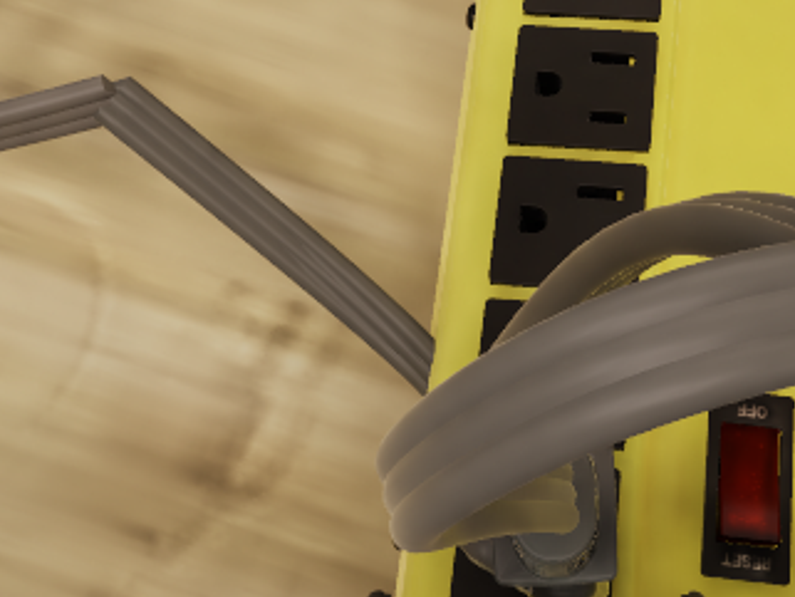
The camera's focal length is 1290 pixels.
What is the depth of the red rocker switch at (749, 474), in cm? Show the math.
Physical span ≈ 2.1 cm
Edge pixels: (749, 426), (749, 544)
Span in pixels = 544 − 426 = 118 px
Depth = focal length × physical span / span in pixels = 1290 × 2.1 / 118 = 23.0 cm
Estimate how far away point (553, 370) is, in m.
0.091
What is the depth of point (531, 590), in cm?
19.5
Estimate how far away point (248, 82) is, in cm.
29.6
